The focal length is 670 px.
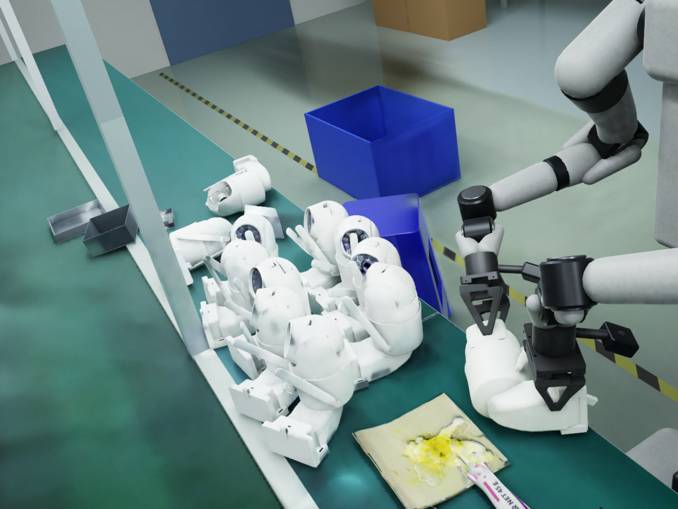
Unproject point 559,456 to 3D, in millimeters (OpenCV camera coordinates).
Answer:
(321, 294, 974)

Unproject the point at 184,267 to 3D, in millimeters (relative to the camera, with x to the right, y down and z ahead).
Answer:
(-355, 30, 1531)

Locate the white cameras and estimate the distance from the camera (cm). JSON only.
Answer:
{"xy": [230, 191], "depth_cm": 184.9}

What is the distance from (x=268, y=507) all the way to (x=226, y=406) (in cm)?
23.6

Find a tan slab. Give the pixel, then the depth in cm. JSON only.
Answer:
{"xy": [430, 457], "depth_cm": 100.4}

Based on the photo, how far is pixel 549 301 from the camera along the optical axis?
0.788m

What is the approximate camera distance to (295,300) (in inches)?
44.42

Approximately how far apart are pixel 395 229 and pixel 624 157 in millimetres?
958

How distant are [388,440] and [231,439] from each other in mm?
279

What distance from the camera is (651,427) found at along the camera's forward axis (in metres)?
1.916

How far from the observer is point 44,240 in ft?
6.438

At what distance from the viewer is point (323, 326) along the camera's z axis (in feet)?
3.386

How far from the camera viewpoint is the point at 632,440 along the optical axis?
1.892 metres

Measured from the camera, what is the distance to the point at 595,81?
0.980m

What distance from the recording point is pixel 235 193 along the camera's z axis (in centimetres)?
178.4

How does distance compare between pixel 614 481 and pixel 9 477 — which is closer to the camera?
pixel 614 481

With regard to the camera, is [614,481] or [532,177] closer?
[614,481]

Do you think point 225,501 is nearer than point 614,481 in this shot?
No

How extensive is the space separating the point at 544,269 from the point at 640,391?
57.88 inches
